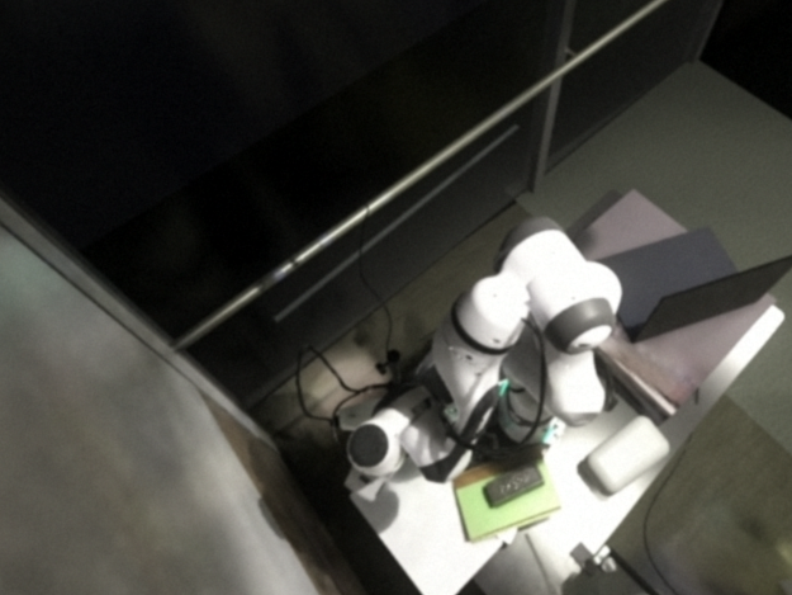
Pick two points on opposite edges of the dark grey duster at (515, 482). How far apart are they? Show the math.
True size ≈ 12.7 cm
Edges: (489, 496), (540, 471)
Size in the image = sqrt((540 - 489)^2 + (496 - 471)^2) = 57 px
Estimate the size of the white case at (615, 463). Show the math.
True size ≈ 19.5 cm
Edges: (592, 481), (658, 430)
Size in the image = sqrt((658 - 592)^2 + (481 - 430)^2) = 83 px
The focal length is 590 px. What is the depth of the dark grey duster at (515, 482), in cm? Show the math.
Distance = focal length * true size / size in the image = 590 * 12.7 / 57 = 131.5 cm
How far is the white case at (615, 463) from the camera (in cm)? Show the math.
Distance = focal length * true size / size in the image = 590 * 19.5 / 83 = 138.6 cm
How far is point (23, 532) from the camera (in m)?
0.443
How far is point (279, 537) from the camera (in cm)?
128.3
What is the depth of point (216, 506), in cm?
97.5
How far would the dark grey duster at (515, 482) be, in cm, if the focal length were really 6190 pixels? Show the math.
Distance = focal length * true size / size in the image = 6190 * 12.7 / 57 = 1379.2 cm
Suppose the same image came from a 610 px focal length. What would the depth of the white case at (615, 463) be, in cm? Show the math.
Distance = focal length * true size / size in the image = 610 * 19.5 / 83 = 143.3 cm
